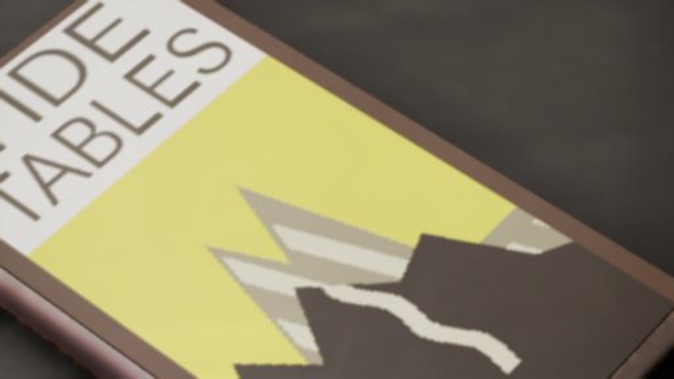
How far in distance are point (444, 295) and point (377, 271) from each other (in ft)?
0.053

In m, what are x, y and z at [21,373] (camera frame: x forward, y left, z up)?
(0.497, 0.071, -0.042)

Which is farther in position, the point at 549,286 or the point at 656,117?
the point at 656,117

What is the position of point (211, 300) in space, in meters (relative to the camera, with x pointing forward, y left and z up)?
(0.486, 0.028, -0.025)

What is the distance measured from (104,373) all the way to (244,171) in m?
0.058

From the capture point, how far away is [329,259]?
0.493m

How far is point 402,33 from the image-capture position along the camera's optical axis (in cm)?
56.6

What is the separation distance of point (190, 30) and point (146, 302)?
0.279 ft

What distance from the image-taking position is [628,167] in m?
0.535

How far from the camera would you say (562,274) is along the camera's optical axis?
0.489m

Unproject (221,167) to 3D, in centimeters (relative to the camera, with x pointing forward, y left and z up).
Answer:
(51.1, 2.7, 0.5)

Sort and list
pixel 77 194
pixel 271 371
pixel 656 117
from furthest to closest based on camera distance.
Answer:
pixel 656 117 → pixel 77 194 → pixel 271 371

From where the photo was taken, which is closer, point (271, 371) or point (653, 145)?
point (271, 371)

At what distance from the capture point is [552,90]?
552 mm

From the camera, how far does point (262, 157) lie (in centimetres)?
51.3

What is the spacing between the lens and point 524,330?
479 millimetres

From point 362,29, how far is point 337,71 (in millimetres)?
16

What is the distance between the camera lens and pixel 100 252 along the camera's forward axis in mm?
495

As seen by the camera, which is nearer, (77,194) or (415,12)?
(77,194)

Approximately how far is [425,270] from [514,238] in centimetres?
2.2

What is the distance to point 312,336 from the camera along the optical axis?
0.479 m

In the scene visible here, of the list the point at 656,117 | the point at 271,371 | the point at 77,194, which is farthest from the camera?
the point at 656,117

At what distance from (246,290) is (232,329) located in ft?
0.037
